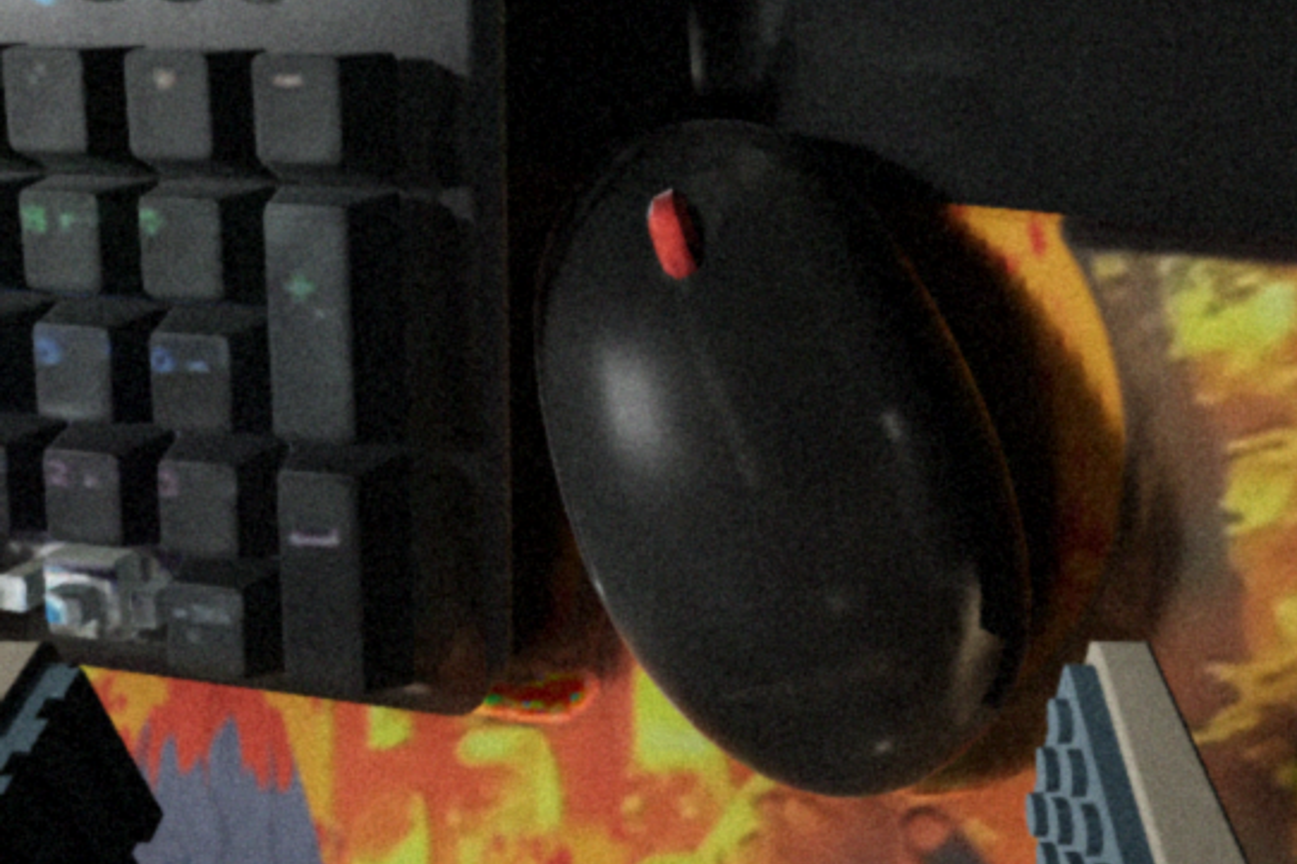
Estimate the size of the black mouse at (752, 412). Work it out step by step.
Actual size ≈ 10.3 cm
Edges: (633, 139), (915, 784)
Size in pixels = √((915 - 633)² + (784 - 139)²) = 704 px
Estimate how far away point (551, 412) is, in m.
0.16
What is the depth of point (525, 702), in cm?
18.1
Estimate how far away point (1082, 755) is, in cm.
7.4
